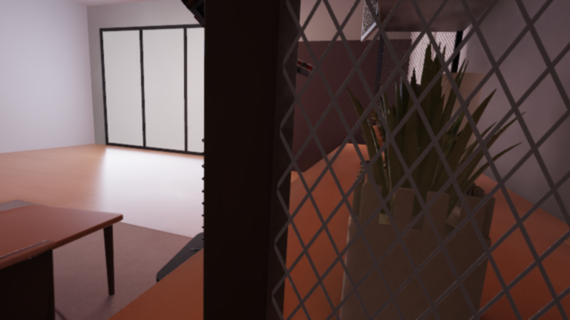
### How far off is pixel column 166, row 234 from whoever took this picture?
Roughly 2.10 meters.

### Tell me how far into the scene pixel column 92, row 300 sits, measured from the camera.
Roughly 1.37 meters.

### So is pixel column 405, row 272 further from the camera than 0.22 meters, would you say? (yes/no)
No.

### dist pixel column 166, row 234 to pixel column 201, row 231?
Roughly 0.24 meters.

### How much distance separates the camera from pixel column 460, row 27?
Roughly 1.02 meters.

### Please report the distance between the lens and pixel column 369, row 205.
Roughly 0.16 meters.

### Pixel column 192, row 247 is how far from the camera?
Roughly 1.43 meters.

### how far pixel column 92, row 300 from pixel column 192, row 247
Roughly 0.51 meters.

